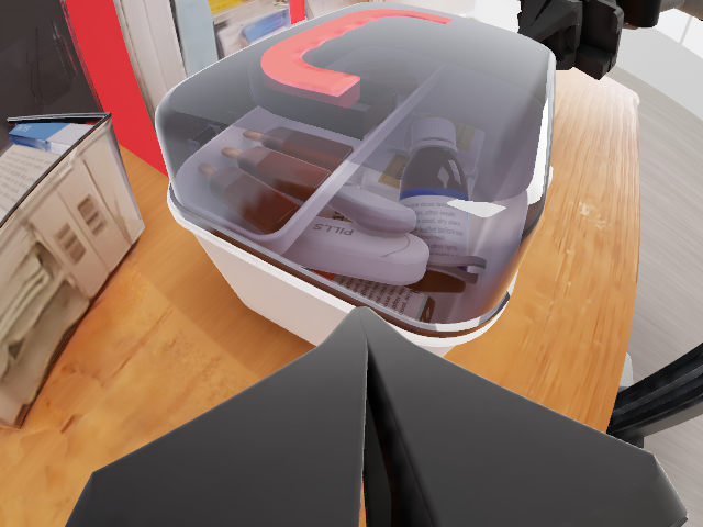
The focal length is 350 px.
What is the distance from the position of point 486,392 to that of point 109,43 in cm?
33.3

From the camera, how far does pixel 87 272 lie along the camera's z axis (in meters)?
0.208

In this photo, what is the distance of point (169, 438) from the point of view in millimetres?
23

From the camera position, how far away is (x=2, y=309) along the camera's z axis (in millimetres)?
134

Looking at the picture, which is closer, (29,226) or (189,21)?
(29,226)

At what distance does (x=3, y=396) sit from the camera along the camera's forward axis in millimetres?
138

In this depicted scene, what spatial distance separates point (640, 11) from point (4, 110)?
67.9 cm

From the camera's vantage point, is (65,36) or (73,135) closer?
(73,135)

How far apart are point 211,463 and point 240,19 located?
365 mm

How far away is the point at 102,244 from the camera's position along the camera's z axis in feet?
0.712

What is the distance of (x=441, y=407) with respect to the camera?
0.030 metres

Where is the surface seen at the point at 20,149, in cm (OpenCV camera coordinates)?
(-28.7, -9.9, 19.1)

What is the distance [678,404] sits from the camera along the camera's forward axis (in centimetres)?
37.0

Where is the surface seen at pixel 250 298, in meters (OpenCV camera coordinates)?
(-0.056, 0.019, 0.187)

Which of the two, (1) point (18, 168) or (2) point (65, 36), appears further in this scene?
(2) point (65, 36)

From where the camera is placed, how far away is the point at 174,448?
0.071 feet

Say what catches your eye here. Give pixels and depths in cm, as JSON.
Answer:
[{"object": "rectangular box", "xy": [90, 201], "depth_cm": 19.0}, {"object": "large carton", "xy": [17, 231], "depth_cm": 13.4}, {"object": "medicine box", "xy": [436, 111], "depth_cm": 9.8}]

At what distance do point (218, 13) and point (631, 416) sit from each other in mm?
932
